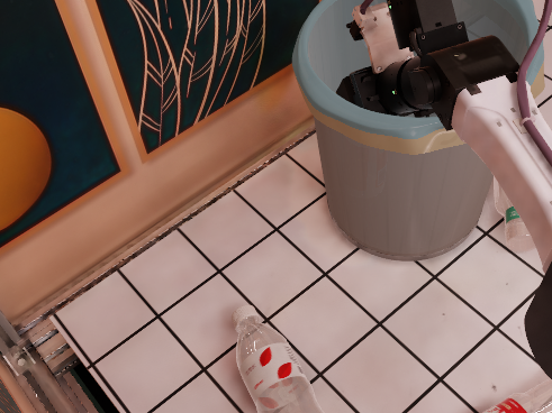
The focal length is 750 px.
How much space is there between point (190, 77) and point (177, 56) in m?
0.044

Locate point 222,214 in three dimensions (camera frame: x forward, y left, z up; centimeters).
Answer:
(105.6, 7.6, -1.2)

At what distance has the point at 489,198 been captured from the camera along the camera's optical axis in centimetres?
103.2

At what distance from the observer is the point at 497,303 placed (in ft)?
3.058

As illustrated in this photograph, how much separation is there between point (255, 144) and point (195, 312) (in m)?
0.296

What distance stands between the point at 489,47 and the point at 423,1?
0.277 feet

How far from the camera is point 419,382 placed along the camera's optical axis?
87.9 centimetres

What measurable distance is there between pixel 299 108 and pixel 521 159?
0.582 meters

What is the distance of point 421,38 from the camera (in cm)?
71.3

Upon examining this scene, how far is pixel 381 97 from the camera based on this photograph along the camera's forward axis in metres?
0.828

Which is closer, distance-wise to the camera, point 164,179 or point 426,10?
point 426,10

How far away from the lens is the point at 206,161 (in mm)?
1077

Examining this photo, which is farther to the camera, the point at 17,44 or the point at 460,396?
the point at 460,396

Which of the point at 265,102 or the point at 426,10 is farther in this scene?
the point at 265,102

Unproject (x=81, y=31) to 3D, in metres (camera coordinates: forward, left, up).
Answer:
(0.804, 0.210, 0.189)

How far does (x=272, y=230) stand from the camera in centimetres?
103.1

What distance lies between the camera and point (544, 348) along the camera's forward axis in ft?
1.991

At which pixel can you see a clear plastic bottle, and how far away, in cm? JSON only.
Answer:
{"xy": [281, 397], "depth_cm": 81.3}
